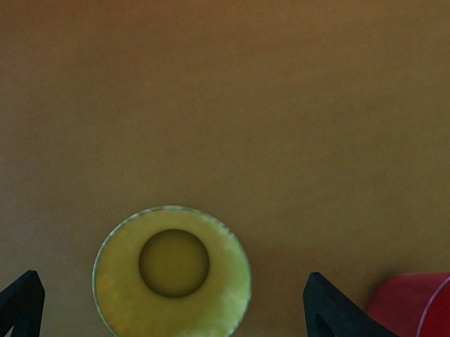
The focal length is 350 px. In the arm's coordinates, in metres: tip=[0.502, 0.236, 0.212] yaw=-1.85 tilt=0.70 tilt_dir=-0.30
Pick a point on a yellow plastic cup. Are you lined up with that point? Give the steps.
Yellow plastic cup: pixel (168, 299)
Spot straight below the gripper: (174, 254)
Offset right in the image: about -0.005 m
Offset up in the image: about -0.033 m
Image right, in the arm's axes = (cos(yaw), sin(yaw)) = (cos(-1.85), sin(-1.85)) = (-0.276, -0.961)
Image up, in the arm's axes = (-sin(yaw), cos(yaw)) = (0.961, -0.276)
Move = offset right * image right + offset up * image up = -0.005 * (-0.276, -0.961) + (-0.033) * (0.961, -0.276) = (-0.030, 0.014) m
Goal = tip + move = (0.502, 0.236) + (-0.030, 0.014) = (0.472, 0.250) m
Distance to move = sqrt((-0.030)^2 + 0.014^2) = 0.033 m
Lined up (within 0.02 m)? 0.033 >= 0.02, so no
